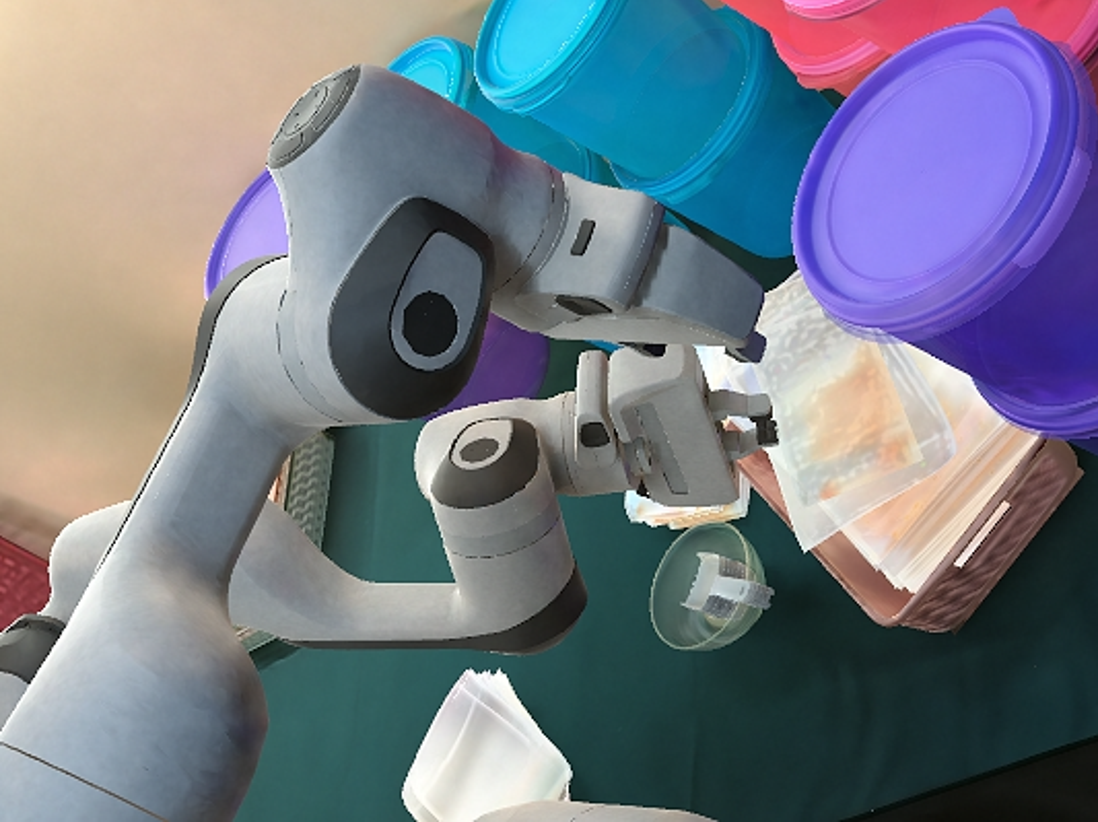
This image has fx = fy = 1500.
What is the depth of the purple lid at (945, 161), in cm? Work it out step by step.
Physical size ≈ 20.7 cm
Edges: (811, 296), (1058, 49)
Apparent size = √((1058 - 811)² + (296 - 49)²) = 349 px
Distance from the camera = focal length · physical size / apparent size = 1500 · 20.7 / 349 = 89.0 cm
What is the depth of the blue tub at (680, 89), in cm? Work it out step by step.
Physical size ≈ 18.0 cm
Edges: (579, 142), (722, 20)
Apparent size = √((722 - 579)² + (142 - 20)²) = 188 px
Distance from the camera = focal length · physical size / apparent size = 1500 · 18.0 / 188 = 143.6 cm
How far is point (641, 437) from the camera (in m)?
1.22
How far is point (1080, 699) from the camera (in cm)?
113.2
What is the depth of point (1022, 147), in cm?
88.3
